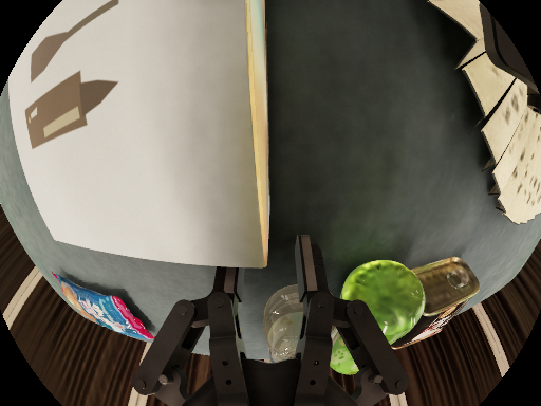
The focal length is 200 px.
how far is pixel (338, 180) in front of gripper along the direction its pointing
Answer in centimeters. 2.4 centimetres
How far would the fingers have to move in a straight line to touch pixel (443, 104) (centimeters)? 14.9 centimetres
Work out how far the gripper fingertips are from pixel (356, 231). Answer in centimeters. 6.3 centimetres
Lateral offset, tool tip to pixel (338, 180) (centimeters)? right by 4.0 centimetres
